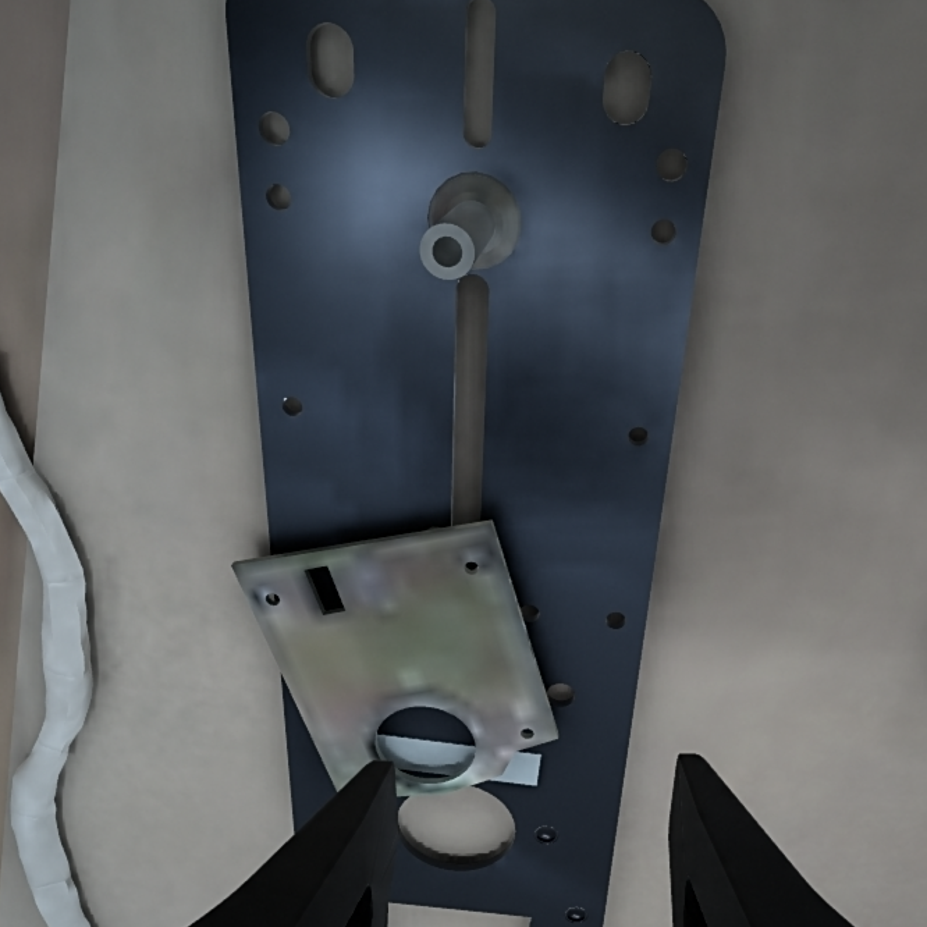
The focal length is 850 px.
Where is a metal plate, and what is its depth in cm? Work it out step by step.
Pixel: (405, 657)
Edges: (291, 692), (523, 620)
Size in pixels = √((523 − 291)² + (692 − 620)²) = 243 px
Real size ≈ 5.0 cm
Depth = focal length × real size ÷ size in pixels = 850 × 5.0 ÷ 243 = 17.5 cm
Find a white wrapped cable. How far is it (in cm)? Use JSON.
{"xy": [50, 870], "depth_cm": 20.1}
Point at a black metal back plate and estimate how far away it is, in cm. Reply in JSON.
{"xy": [386, 382], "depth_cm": 14.7}
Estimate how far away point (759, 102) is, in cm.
13.1
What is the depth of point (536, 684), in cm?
16.8
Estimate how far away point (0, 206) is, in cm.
14.2
